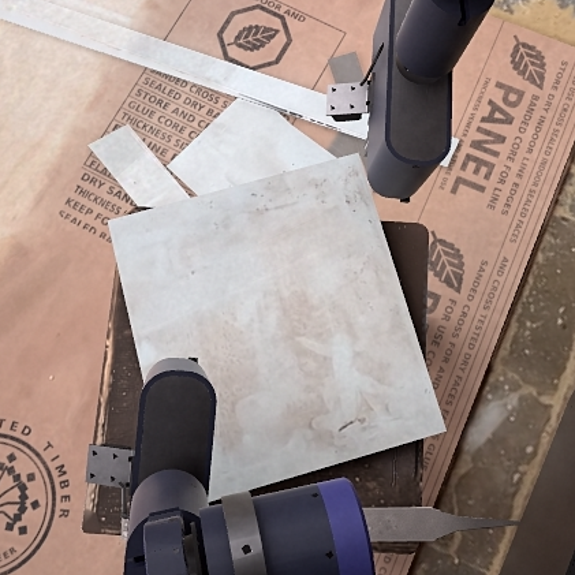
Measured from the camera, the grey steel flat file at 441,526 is 0.8 meters away.
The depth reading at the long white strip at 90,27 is 1.4 meters.
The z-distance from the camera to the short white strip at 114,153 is 1.4 meters.
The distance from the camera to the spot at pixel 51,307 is 1.3 meters.
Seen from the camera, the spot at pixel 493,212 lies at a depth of 1.3 meters.
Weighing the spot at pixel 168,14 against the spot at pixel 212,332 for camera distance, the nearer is the spot at pixel 212,332.
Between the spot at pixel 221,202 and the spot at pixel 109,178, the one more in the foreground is the spot at pixel 221,202.
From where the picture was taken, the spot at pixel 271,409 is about 0.8 meters away.
